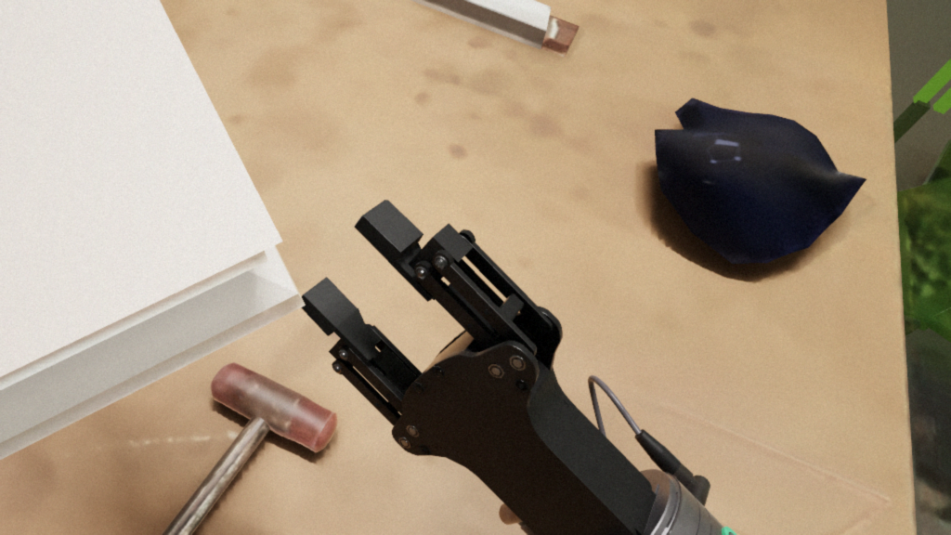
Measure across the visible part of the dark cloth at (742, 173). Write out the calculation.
True size ≈ 18.8 cm
Endpoints: (677, 117), (816, 238)
Size in the image = sqrt((816 - 677)^2 + (238 - 117)^2) = 184 px
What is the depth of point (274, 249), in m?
0.19
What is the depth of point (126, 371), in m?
0.17
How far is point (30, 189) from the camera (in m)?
0.17
